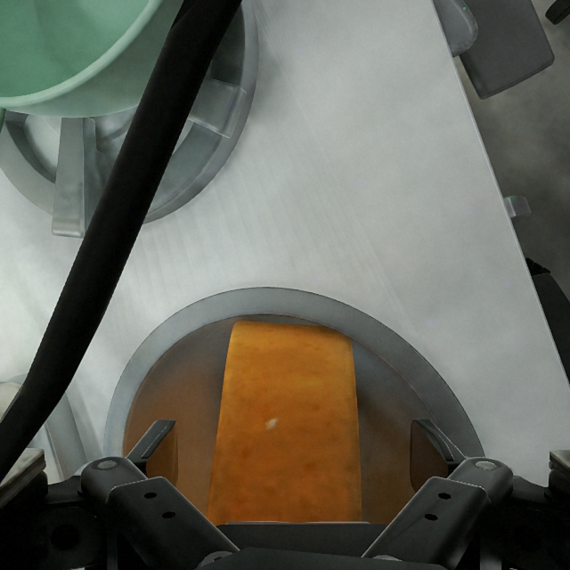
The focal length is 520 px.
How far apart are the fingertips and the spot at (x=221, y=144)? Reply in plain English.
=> From the fingertips, the distance to the spot at (x=221, y=144) comes to 10.9 centimeters.
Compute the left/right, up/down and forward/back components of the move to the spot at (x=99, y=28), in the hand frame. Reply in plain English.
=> Reaching the spot at (x=99, y=28) means the fingers travel 6.9 centimeters left, 14.2 centimeters up and 1.5 centimeters forward.
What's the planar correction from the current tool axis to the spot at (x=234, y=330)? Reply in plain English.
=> Aligning the claw with the spot at (x=234, y=330) in the end effector's frame takes 2.1 centimeters left and 3.4 centimeters up.
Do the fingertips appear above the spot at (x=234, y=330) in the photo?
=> No.
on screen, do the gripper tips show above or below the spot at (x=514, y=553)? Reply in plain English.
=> In the photo, the gripper tips are above the spot at (x=514, y=553).
